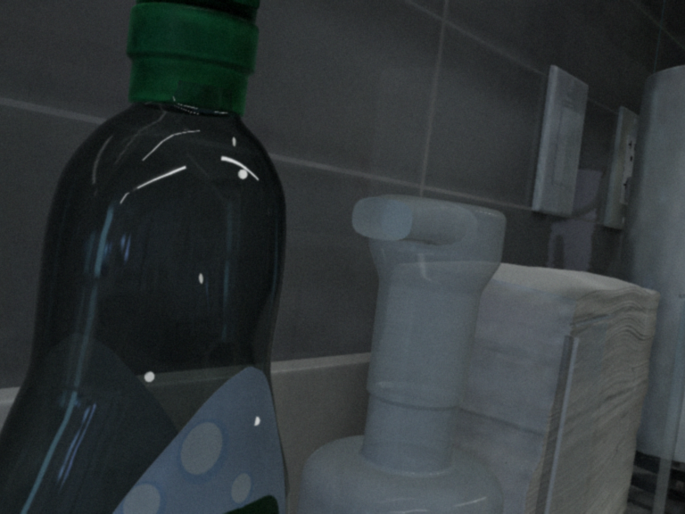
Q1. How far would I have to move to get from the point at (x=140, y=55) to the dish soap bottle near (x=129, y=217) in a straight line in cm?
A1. 4.0

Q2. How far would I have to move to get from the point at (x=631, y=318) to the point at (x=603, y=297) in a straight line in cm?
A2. 7.9

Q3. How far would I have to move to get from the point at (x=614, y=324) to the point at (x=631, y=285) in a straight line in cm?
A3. 3.9

